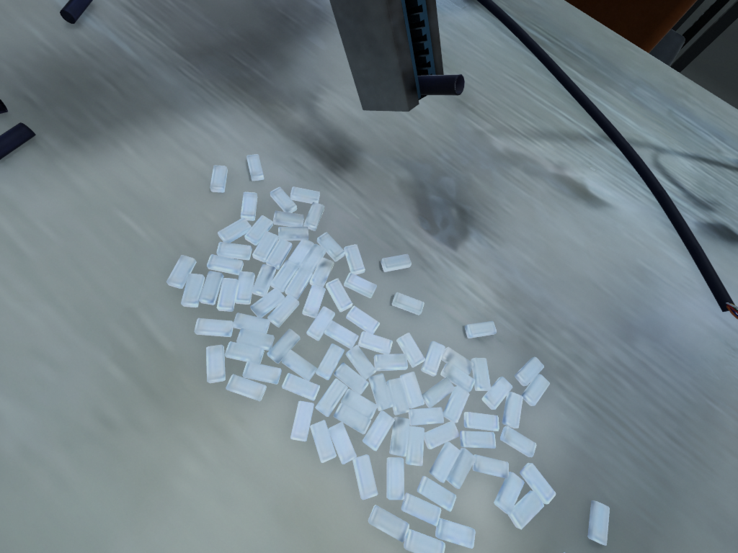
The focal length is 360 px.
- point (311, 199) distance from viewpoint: 0.158 m
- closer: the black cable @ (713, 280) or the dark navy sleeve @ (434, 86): The dark navy sleeve
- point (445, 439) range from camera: 0.128 m
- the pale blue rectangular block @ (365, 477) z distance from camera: 0.119 m
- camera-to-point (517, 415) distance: 0.136 m
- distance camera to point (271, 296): 0.137 m
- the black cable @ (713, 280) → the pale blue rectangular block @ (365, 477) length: 0.197 m
